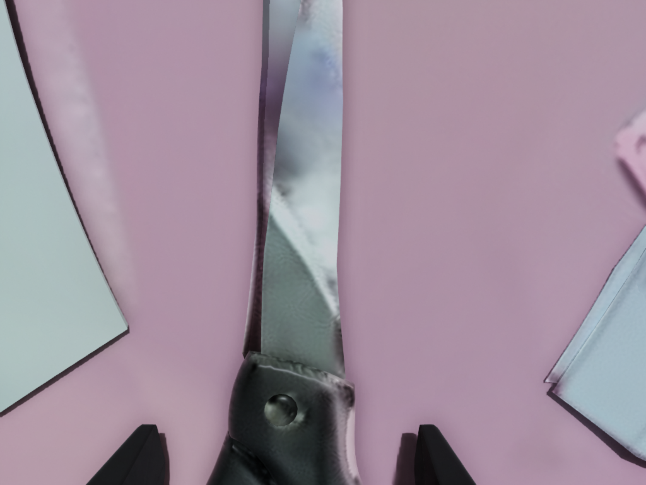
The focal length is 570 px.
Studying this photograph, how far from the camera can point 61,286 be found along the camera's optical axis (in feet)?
0.393

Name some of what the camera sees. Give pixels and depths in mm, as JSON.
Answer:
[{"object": "black scissors", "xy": [282, 408], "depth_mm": 115}]

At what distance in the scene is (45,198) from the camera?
114 millimetres

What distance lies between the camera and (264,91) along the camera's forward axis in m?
0.118

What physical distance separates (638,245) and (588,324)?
20 millimetres

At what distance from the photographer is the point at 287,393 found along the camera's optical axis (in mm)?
118

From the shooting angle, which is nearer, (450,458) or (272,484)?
(450,458)

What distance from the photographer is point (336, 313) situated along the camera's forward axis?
4.73 inches

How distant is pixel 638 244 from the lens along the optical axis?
122 mm

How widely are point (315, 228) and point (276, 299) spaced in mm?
17

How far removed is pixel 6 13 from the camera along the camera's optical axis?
10.7cm

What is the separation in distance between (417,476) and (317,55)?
3.43 inches

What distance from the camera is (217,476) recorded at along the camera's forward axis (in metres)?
0.122

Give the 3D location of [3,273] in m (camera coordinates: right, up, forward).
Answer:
(-0.067, -0.007, 0.119)

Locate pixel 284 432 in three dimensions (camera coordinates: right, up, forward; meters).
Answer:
(-0.008, -0.039, 0.119)
